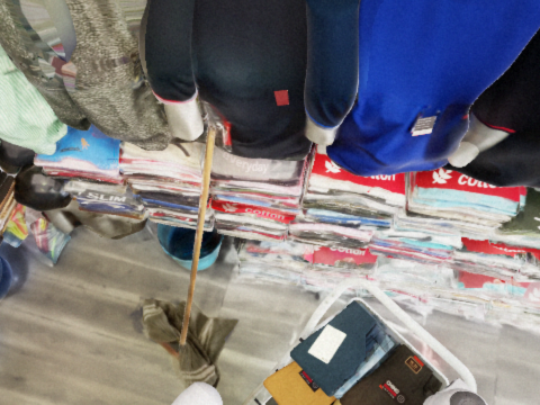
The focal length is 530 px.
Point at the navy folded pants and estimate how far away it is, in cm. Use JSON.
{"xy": [314, 353], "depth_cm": 163.6}
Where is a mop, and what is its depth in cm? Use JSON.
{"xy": [192, 340], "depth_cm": 237.6}
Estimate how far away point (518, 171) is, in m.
1.363
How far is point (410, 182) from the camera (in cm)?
165.5
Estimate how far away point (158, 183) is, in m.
1.793
